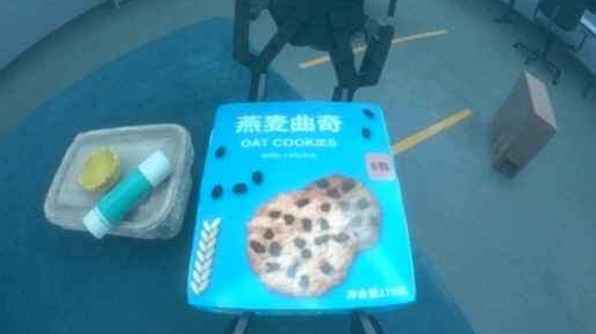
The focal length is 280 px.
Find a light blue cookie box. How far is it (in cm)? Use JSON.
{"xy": [309, 195], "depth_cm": 17.5}
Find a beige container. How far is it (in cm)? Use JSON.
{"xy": [179, 205], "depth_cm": 24.4}
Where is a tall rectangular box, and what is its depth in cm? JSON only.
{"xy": [528, 116], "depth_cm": 91.3}
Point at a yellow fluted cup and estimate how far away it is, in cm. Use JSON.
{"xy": [106, 161], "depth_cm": 22.7}
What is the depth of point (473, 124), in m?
1.362
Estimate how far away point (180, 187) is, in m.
0.245
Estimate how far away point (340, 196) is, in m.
0.174
